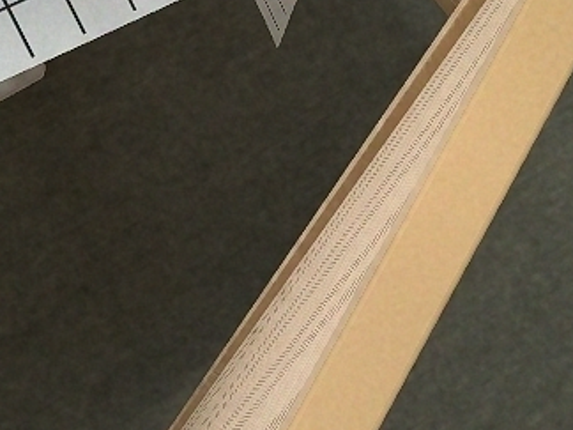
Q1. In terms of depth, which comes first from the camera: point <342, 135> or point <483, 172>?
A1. point <483, 172>

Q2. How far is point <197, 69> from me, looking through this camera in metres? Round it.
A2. approximately 2.5 metres

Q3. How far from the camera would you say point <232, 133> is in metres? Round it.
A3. approximately 2.4 metres

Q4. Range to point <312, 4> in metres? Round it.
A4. approximately 2.5 metres

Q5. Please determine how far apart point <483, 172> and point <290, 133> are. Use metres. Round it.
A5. approximately 1.8 metres

